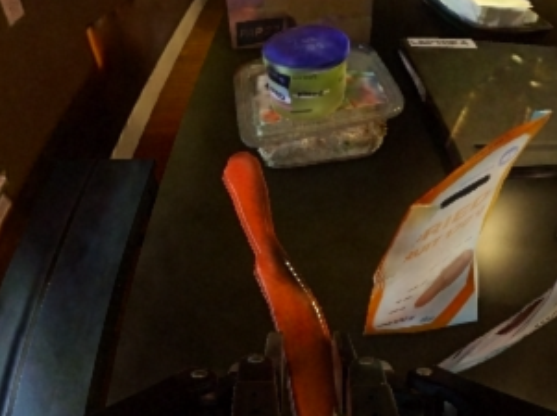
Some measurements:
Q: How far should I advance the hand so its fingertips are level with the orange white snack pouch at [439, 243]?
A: Along the gripper's pointing direction, the orange white snack pouch at [439, 243] lies ahead of the fingertips by 5.8cm.
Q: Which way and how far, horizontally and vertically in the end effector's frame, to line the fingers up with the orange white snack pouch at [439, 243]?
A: In the gripper's frame, pointing the fingers straight at the orange white snack pouch at [439, 243] calls for a shift of 8.0cm to the right and 4.1cm up.
